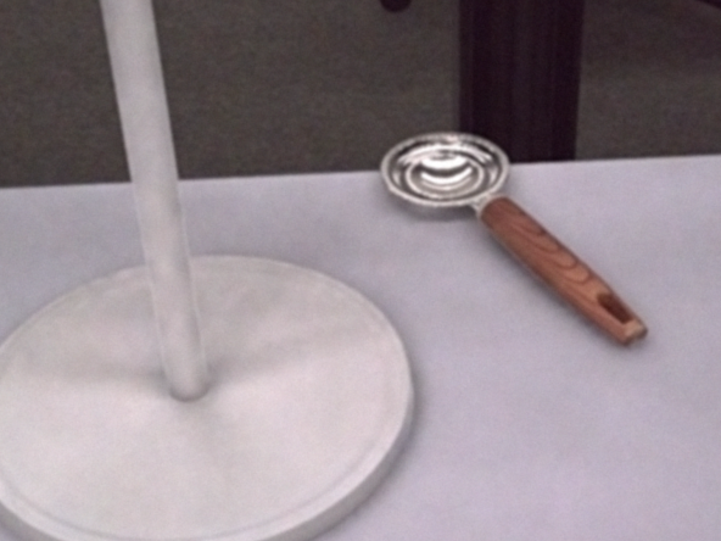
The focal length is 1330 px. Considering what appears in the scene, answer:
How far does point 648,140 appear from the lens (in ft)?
6.344

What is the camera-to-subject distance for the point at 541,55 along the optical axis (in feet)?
3.661

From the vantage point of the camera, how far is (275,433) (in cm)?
60.5

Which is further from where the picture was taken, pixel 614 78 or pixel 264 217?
pixel 614 78

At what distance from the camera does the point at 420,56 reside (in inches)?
85.36

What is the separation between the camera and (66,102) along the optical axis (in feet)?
6.895

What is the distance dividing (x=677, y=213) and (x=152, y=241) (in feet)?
1.044

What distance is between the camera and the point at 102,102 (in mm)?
2096

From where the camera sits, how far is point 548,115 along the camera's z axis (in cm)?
115.0

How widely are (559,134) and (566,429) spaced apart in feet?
1.860

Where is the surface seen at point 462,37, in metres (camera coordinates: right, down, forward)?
(0.084, -0.192, 1.106)

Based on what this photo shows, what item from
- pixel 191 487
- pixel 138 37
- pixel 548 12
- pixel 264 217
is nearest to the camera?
pixel 138 37

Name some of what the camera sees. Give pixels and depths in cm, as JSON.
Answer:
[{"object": "egg separator", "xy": [460, 189], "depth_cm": 77.0}, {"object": "white utensil stand", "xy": [99, 446], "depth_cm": 60.2}]

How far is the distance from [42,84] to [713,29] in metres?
1.094

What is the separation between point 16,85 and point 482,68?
4.095 feet

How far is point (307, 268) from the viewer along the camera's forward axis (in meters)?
0.701

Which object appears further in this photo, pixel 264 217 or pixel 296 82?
pixel 296 82

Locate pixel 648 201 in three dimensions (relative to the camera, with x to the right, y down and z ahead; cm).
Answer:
(16.1, -3.9, 75.8)
